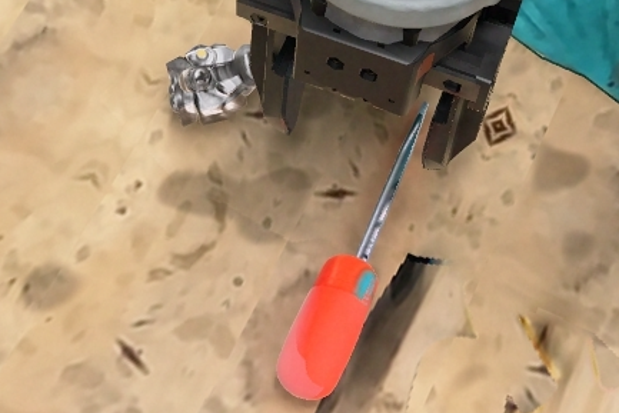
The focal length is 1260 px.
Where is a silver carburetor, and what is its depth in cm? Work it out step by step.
Pixel: (200, 95)
Endpoints: (208, 45), (214, 122)
Size in the image = √((214 - 208)² + (122 - 45)²) = 77 px
True size ≈ 3.1 cm
Distance = focal length × true size / size in the image = 1260 × 3.1 / 77 = 50.7 cm
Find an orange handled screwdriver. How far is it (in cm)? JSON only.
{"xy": [350, 295], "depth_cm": 44.6}
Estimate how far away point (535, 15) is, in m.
0.523
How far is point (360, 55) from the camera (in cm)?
35.1
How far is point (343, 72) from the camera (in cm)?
36.0
